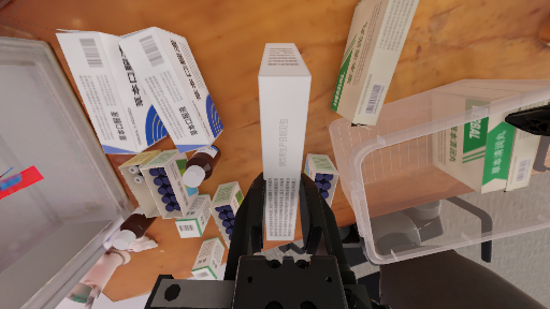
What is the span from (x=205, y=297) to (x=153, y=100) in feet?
0.827

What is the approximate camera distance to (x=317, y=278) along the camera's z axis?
0.210 feet

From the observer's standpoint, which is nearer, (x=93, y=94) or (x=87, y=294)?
(x=93, y=94)

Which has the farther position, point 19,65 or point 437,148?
point 437,148

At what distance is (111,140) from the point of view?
0.875ft

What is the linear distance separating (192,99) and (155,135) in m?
0.112

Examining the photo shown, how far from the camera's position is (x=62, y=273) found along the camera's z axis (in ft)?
0.907

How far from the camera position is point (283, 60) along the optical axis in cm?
11.7

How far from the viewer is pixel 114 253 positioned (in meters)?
0.465

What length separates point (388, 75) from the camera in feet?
0.741

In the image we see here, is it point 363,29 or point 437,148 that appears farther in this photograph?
point 437,148

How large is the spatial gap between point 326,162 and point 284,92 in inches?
10.45

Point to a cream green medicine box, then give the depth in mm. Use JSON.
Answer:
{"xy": [394, 17], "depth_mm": 203}

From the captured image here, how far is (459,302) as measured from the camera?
0.862ft

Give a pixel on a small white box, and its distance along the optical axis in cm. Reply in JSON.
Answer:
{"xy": [186, 225], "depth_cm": 34.0}

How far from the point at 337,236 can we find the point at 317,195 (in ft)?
0.078

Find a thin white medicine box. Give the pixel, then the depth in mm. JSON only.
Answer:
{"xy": [283, 186], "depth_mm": 137}

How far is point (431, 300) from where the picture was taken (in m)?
0.277

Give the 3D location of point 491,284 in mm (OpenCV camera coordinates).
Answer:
(311, 187, 278)

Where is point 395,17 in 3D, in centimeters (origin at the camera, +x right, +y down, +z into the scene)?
(12.7, -14.4, 20.3)
